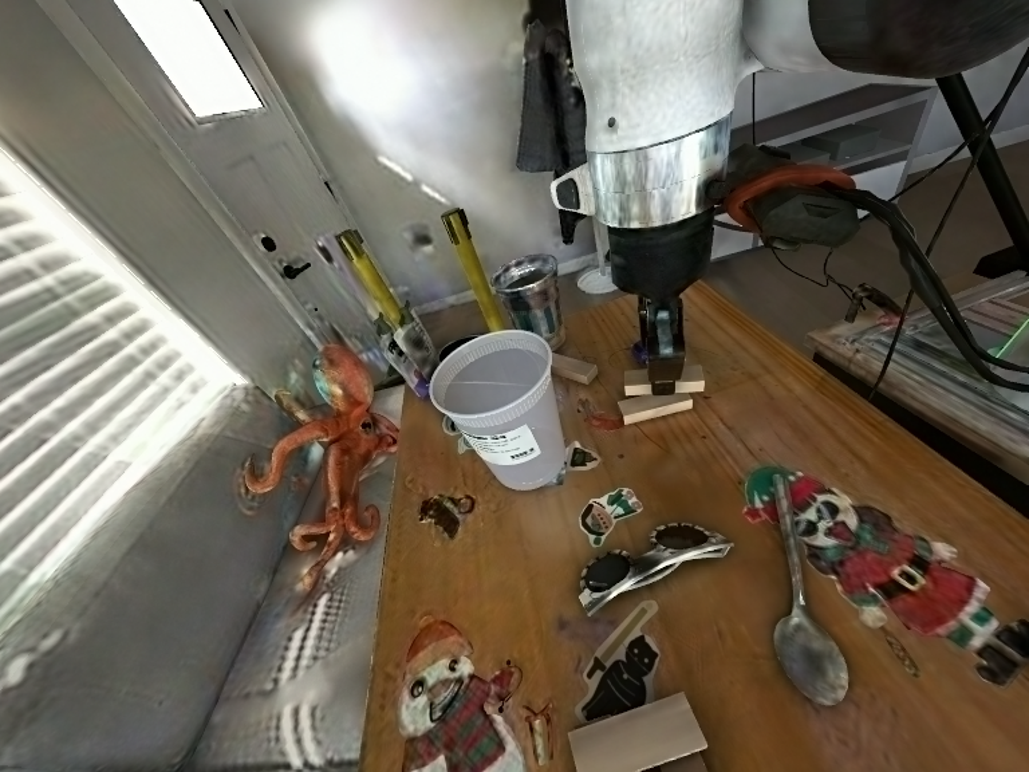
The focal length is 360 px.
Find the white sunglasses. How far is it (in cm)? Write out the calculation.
Position in the image: (694, 539)
Edge pixels: (582, 589), (715, 530)
Size in pixels = sqrt((715 - 582)**2 + (589 - 530)**2) = 145 px
Physical size ~ 11.8 cm
Depth = focal length * physical size / size in pixels = 360 * 11.8 / 145 = 29.3 cm
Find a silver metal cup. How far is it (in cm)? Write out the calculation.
Position in the image: (520, 292)
Edge pixels: (504, 306), (559, 301)
Size in pixels = sqrt((559 - 504)**2 + (306 - 301)**2) = 55 px
Physical size ~ 7.8 cm
Depth = focal length * physical size / size in pixels = 360 * 7.8 / 55 = 51.1 cm
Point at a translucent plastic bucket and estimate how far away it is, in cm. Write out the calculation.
Position in the image: (496, 377)
Edge pixels: (465, 344), (564, 461)
Size in pixels = sqrt((564 - 465)**2 + (461 - 344)**2) = 153 px
Physical size ~ 16.2 cm
Depth = focal length * physical size / size in pixels = 360 * 16.2 / 153 = 38.1 cm
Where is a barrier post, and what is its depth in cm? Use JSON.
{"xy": [472, 268], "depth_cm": 130.8}
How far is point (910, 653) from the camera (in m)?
0.225
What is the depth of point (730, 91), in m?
0.204
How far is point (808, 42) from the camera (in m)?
0.171
